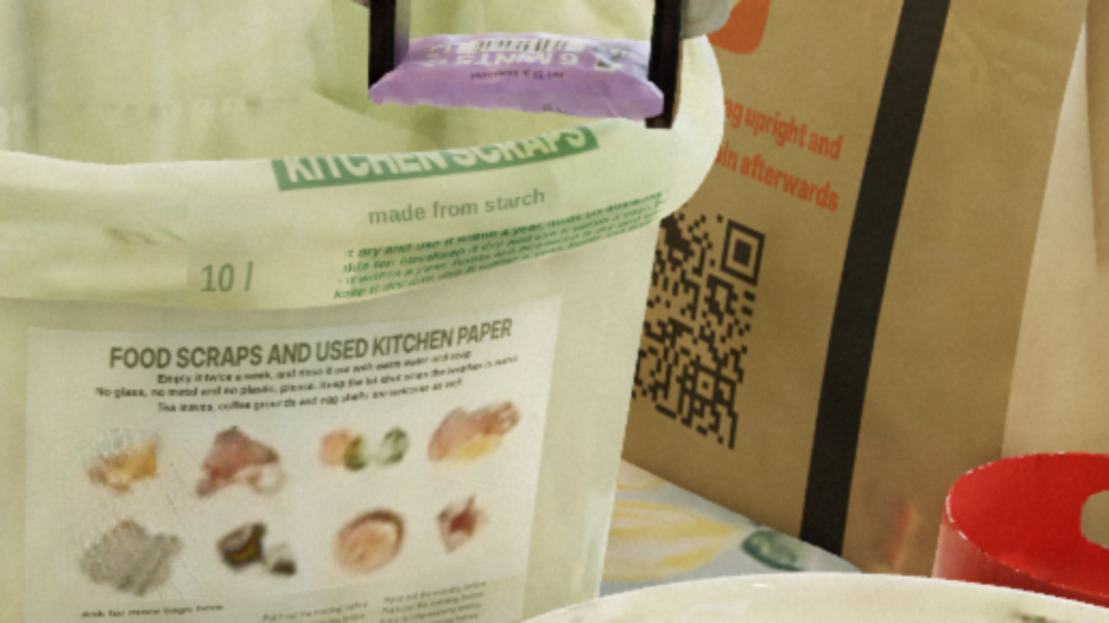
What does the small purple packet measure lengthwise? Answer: Roughly 0.06 metres.
